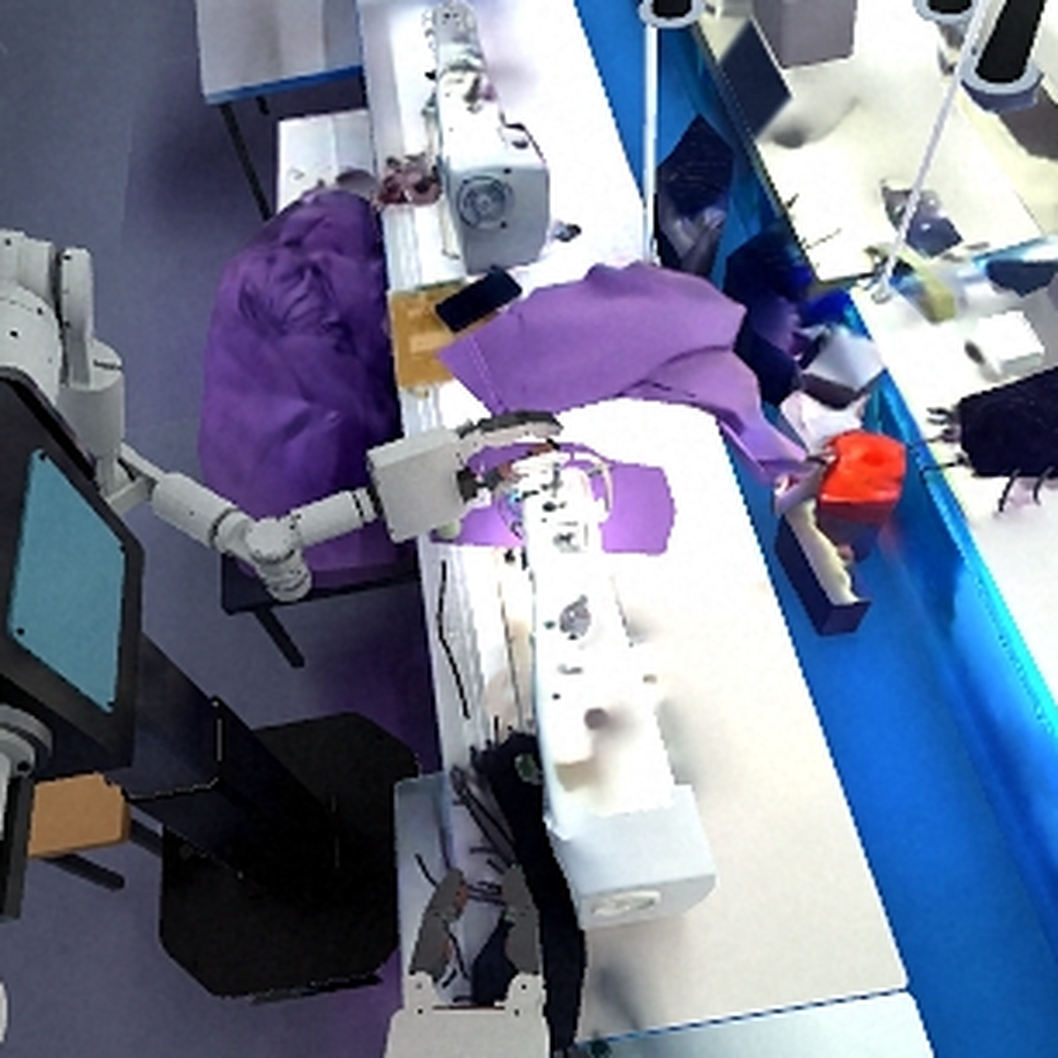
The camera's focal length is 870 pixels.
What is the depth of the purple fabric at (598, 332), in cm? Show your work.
True size ≈ 43.4 cm
Opposite edges: (494, 376), (715, 284)
Size in the image = √((715 − 494)² + (376 − 284)²) = 239 px
Depth = focal length × true size ÷ size in the image = 870 × 43.4 ÷ 239 = 158.0 cm
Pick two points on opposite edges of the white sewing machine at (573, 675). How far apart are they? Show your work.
True size ≈ 57.1 cm
Opposite edges: (511, 488), (655, 919)
Size in the image = √((655 − 511)² + (919 − 488)²) = 454 px
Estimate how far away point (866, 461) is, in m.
1.40
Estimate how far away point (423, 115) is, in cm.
194.3
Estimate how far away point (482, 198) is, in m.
1.52
